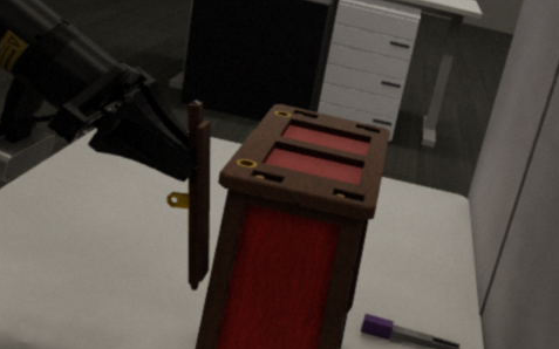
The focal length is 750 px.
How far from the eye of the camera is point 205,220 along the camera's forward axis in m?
0.62

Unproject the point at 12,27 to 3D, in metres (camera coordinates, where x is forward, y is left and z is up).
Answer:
(0.573, 0.188, 0.104)

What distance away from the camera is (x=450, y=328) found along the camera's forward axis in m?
0.81

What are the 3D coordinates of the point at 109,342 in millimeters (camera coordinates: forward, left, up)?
(704, 152, -154)

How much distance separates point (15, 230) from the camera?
874mm

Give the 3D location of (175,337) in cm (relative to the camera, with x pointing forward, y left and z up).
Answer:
(72.4, 9.7, -15.5)

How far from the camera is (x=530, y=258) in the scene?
0.67 meters

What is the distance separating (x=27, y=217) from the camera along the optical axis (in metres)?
0.91

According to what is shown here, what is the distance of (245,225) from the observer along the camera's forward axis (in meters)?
0.52

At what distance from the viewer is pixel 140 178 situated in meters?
1.06

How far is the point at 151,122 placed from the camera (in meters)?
0.58

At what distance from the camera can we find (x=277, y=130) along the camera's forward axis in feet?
1.99
